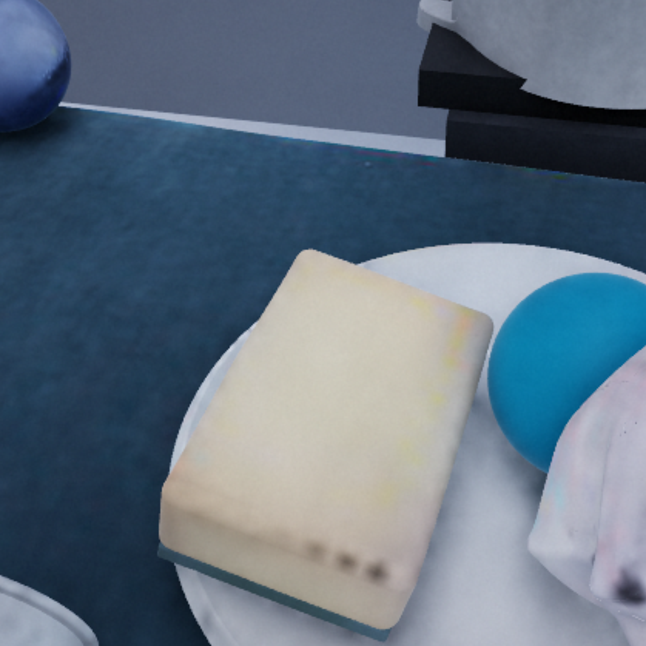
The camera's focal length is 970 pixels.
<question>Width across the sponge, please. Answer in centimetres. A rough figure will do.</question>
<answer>7</answer>
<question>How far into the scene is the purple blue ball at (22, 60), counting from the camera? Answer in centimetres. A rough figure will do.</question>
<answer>40</answer>
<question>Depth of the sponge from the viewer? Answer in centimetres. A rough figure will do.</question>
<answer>28</answer>
